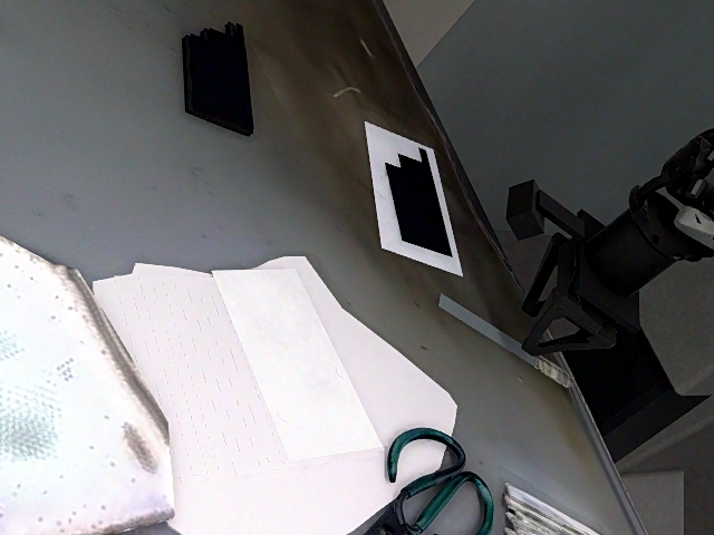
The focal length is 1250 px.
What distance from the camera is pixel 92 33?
1.026 m

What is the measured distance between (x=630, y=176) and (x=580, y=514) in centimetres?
184.0

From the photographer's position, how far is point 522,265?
272.2 centimetres

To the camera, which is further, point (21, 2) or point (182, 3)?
point (182, 3)

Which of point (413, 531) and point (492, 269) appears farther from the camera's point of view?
point (492, 269)

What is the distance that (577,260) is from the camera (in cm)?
100.5

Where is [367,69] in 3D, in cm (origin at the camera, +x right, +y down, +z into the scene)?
(1.1, -19.7, 124.1)

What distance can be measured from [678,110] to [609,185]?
250mm

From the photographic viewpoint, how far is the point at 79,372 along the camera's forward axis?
79.7cm

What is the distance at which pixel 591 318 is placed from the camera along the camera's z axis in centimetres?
100.5

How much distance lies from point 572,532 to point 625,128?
1708 mm

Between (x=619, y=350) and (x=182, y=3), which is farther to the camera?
(x=619, y=350)

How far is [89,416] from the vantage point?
0.782m

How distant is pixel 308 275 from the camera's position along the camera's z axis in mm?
996

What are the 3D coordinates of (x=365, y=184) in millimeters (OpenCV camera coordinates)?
(8, -75, 1121)

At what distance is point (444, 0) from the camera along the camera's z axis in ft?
6.636

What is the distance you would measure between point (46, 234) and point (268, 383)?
18.8 cm
